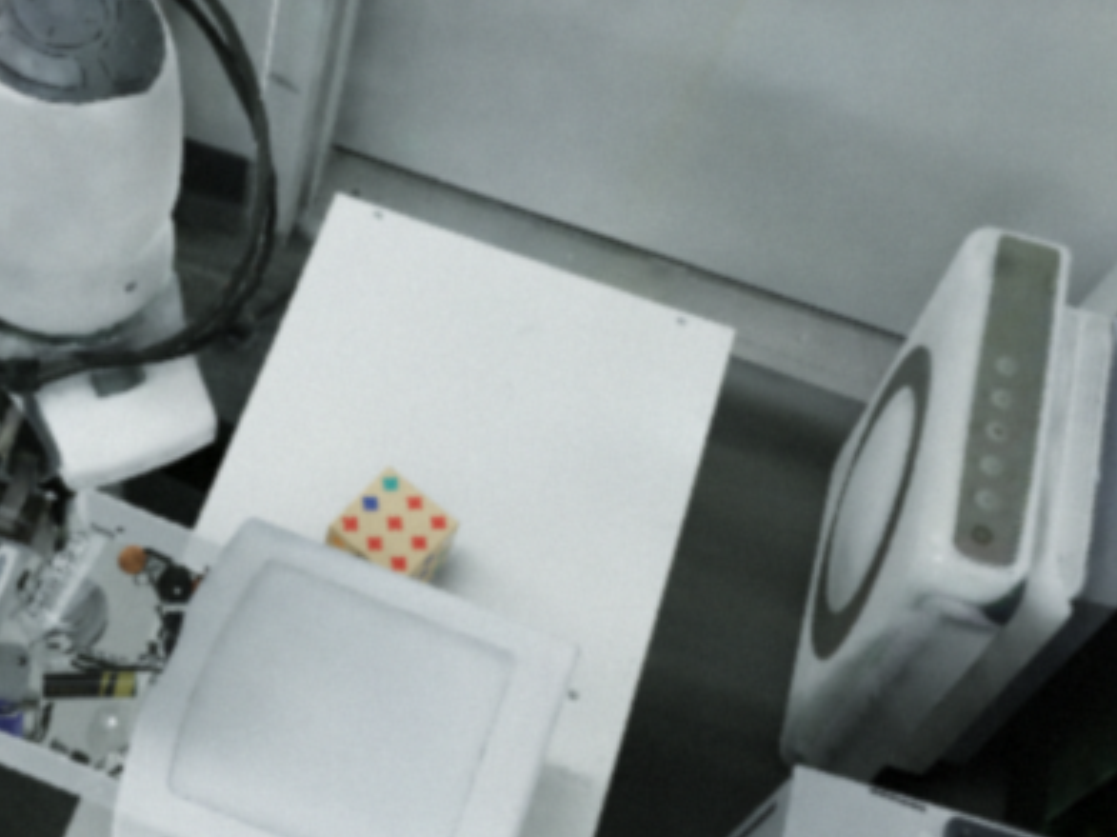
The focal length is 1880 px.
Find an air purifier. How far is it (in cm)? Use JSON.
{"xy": [1001, 567], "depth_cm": 165.6}
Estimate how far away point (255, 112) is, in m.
0.72
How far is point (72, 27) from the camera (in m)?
0.61
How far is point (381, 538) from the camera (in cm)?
113.4
